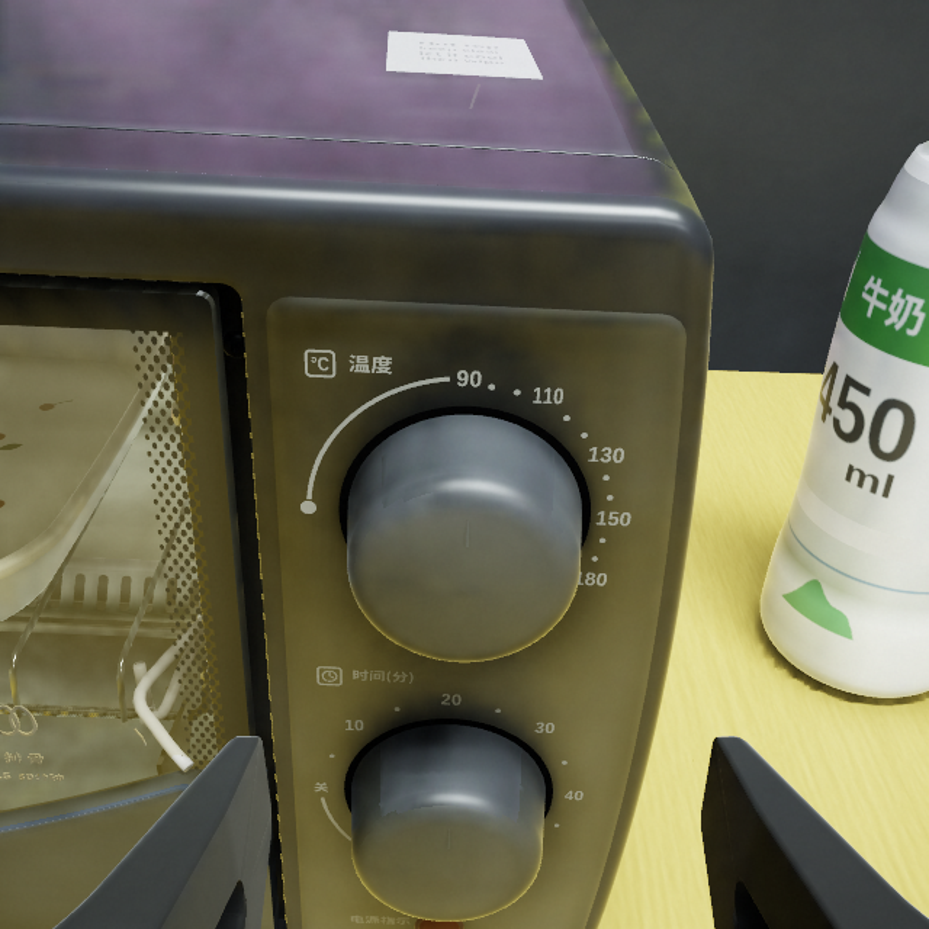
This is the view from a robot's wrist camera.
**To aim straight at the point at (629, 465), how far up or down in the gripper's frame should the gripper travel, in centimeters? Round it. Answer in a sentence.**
From the hand camera's perspective, the point at (629, 465) is offset from the gripper centerline by 1 cm up.

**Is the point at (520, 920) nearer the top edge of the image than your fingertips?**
No.

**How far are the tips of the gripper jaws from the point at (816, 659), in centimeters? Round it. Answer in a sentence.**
The distance from the fingertips to the point at (816, 659) is 25 cm.

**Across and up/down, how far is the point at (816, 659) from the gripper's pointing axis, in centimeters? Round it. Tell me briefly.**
Move 11 cm to the right and 14 cm down.

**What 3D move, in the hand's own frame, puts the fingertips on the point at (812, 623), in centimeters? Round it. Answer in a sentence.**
Move the gripper 11 cm to the right, 12 cm down and 18 cm forward.

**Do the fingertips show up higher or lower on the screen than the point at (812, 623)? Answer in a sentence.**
The fingertips are lower in the shot.

